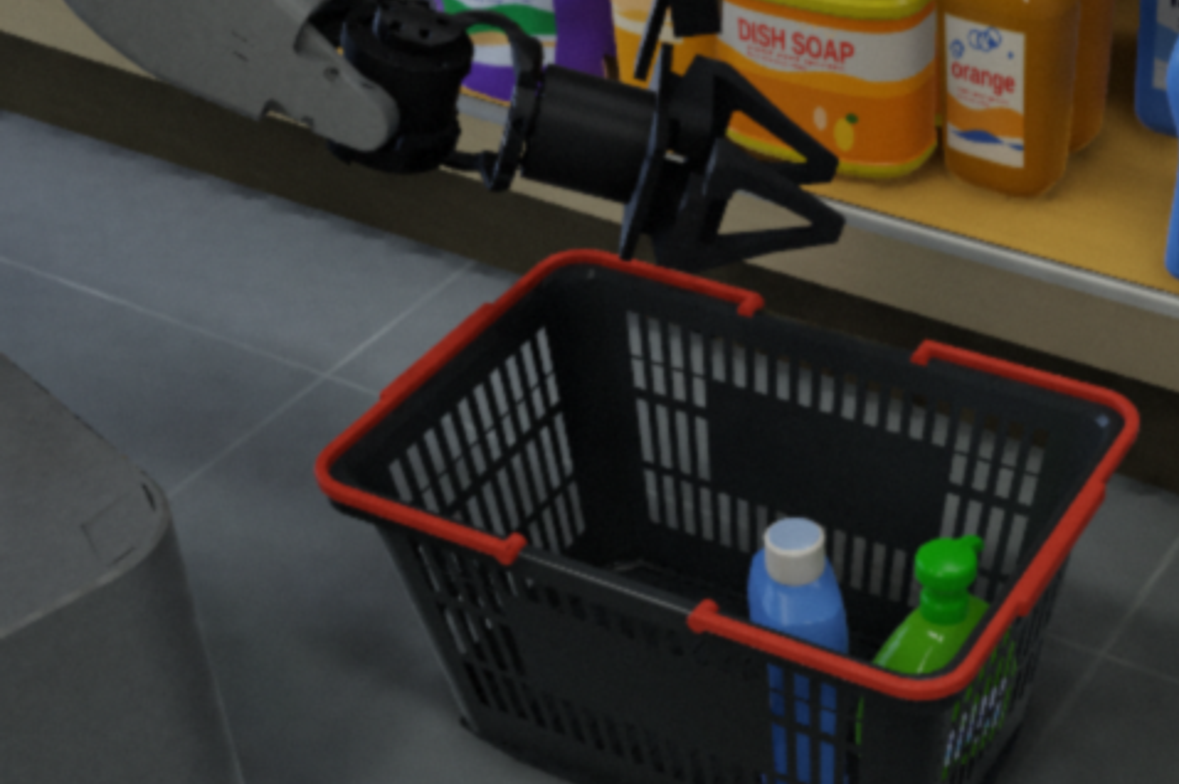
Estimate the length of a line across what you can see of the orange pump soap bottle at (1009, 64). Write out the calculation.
Real size ≈ 8.3 cm
Endpoints: (940, 64), (1074, 64)
Apparent size = 1074 − 940 = 134 px
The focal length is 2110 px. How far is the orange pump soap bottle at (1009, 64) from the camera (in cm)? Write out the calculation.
Distance from the camera = focal length × real size ÷ apparent size = 2110 × 8.3 ÷ 134 = 130.7 cm
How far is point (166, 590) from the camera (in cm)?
96.4
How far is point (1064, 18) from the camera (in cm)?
126.5
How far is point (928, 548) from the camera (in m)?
1.094
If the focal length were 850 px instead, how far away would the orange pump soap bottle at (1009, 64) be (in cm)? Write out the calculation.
Distance from the camera = focal length × real size ÷ apparent size = 850 × 8.3 ÷ 134 = 52.6 cm
